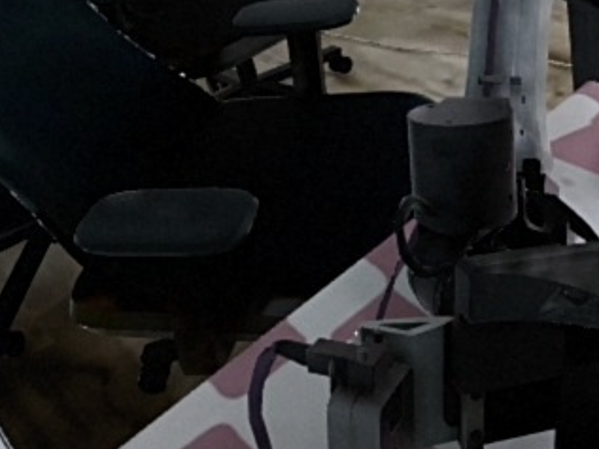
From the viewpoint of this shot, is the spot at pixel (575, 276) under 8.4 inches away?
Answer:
no
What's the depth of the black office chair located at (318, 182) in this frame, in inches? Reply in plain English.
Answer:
I'd estimate 49.5 inches.
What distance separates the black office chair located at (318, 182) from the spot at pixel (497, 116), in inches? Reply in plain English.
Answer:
It's about 33.8 inches.
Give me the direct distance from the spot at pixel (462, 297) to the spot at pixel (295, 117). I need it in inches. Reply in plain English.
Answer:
Roughly 43.7 inches in a straight line.
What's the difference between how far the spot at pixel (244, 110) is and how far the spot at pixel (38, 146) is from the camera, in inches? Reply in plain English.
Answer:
9.6 inches farther.
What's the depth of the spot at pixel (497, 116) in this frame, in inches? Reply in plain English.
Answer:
15.8 inches from the camera.
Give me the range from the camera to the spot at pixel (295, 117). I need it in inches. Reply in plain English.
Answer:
Roughly 55.7 inches from the viewpoint.
